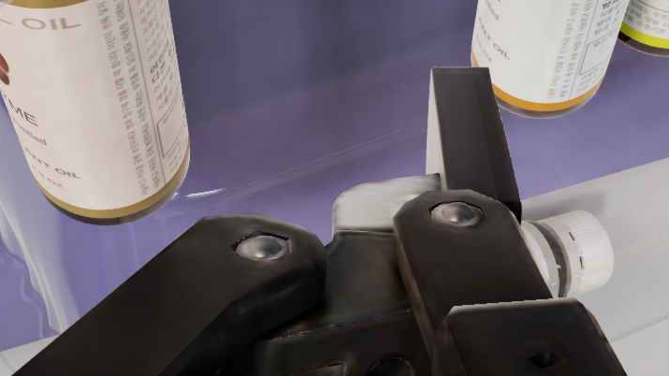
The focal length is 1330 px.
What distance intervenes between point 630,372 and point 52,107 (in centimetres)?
41.8

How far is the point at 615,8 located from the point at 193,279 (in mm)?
110

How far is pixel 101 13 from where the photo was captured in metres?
0.153

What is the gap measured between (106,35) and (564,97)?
9.3 centimetres

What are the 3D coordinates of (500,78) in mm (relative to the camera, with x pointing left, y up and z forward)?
(-28, 18, 223)

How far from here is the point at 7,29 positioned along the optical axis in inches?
6.07

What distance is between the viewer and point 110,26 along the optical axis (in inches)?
6.12

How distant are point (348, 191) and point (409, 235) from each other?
0.068 feet

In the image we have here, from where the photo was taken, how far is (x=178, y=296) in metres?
0.113

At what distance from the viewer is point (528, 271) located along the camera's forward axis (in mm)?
116

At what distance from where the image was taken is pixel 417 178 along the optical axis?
14.6 cm

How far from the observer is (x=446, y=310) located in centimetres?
11.0

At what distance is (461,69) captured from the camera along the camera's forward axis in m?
0.164

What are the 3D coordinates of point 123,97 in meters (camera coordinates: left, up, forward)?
(0.027, 0.011, 0.169)

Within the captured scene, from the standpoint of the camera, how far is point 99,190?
0.187m

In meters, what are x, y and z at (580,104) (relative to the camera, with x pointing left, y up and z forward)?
(-0.042, 0.014, 0.228)
